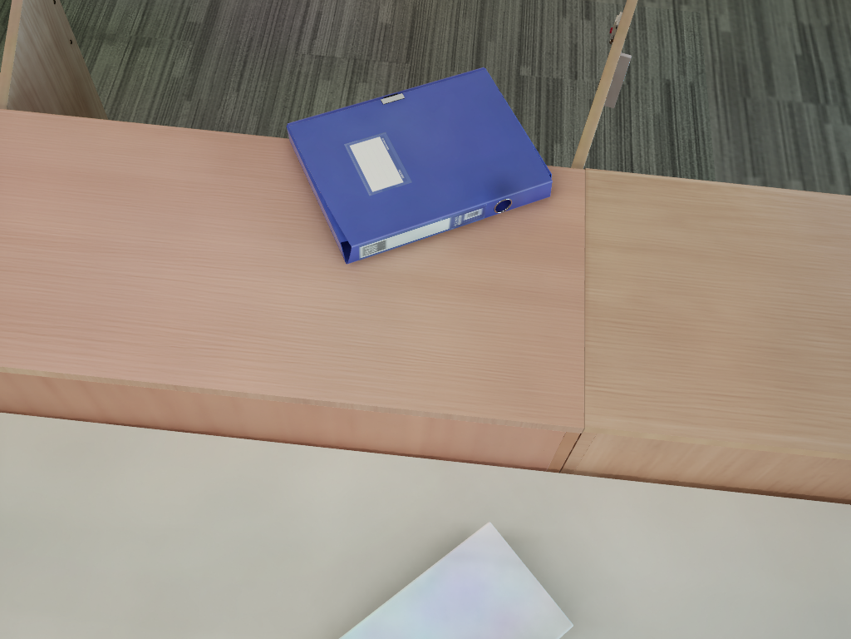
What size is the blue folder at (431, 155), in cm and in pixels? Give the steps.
Physical size ≈ 32.2 cm
Endpoints: (314, 195), (521, 125)
Apparent size = √((521 − 314)² + (195 − 125)²) = 219 px
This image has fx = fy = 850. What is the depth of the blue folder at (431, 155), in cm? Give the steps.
Distance = focal length × physical size / apparent size = 850 × 32.2 / 219 = 125.0 cm
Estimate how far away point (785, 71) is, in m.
2.63
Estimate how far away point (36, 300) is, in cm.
111.0
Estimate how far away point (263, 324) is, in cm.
110.9
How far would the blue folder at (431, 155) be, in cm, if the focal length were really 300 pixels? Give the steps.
Distance = focal length × physical size / apparent size = 300 × 32.2 / 219 = 44.1 cm
